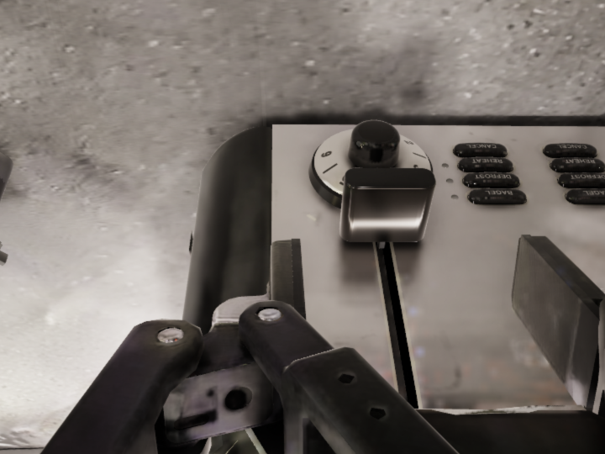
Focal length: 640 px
Point (451, 75) has a depth from the camera of 11.3 inches.
Seen from the camera, point (102, 225) lies at a depth of 13.7 inches.
Checking point (442, 18) against point (305, 451), the farther from the camera turns out to be point (442, 18).
Between point (17, 113) and point (442, 18), the distance is 7.8 inches.
When point (586, 392) and point (17, 113) are compared by distance to the camera, the closer is point (586, 392).
The depth at point (281, 308) is 4.9 inches.
The Euclidean distance from point (102, 225) to point (451, 75) measures 7.8 inches.
